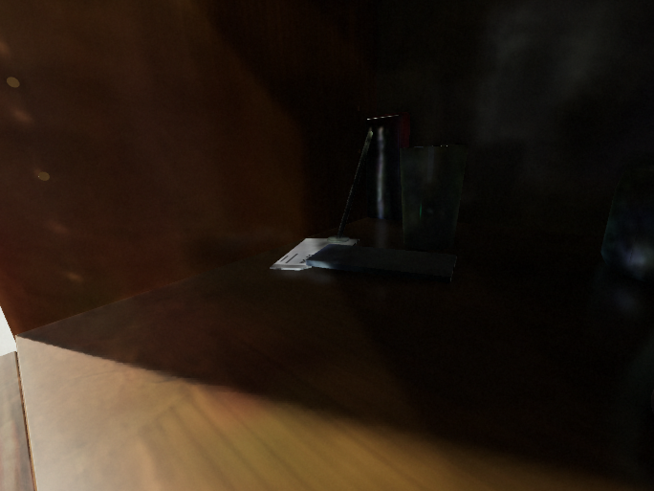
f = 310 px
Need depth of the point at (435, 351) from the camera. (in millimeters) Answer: 139
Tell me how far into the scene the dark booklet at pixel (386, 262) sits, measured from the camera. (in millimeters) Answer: 232
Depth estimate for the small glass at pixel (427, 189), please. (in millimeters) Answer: 254
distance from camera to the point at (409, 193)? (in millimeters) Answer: 265
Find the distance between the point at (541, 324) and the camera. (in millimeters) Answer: 156
